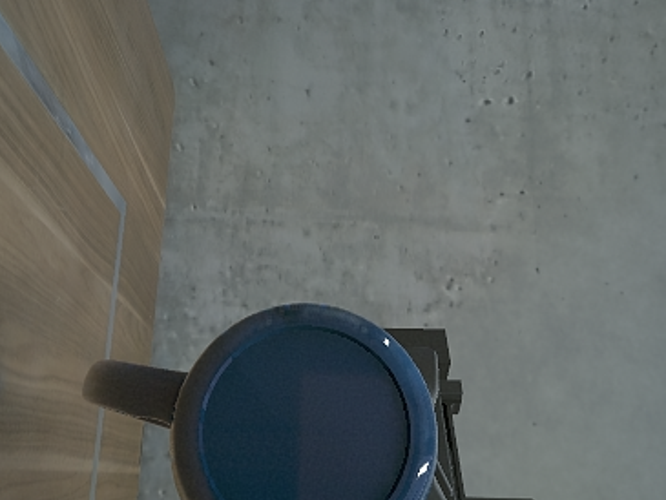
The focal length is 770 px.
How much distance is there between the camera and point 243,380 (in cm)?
20.3

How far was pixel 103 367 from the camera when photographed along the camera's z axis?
0.243 metres

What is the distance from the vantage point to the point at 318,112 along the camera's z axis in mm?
1119

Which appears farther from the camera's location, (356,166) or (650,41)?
(650,41)

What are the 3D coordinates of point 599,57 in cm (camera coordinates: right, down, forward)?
(40.0, -28.9, 117.2)

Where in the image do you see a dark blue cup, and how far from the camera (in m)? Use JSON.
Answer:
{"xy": [296, 409], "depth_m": 0.201}

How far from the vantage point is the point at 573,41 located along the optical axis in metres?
1.178

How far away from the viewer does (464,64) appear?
115.5 centimetres

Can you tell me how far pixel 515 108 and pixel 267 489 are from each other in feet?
3.349

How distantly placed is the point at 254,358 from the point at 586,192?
3.226ft

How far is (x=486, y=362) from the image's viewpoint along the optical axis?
1.024 m

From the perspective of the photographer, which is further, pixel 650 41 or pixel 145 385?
pixel 650 41

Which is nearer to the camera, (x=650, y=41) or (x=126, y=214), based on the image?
(x=126, y=214)

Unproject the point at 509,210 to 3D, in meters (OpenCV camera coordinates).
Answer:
(0.248, -0.055, 1.090)

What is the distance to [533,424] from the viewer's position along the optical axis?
3.290 ft

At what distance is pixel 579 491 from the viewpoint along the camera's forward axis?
98.1cm

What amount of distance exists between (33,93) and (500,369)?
0.701 m

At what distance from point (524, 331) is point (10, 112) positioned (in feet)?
2.436
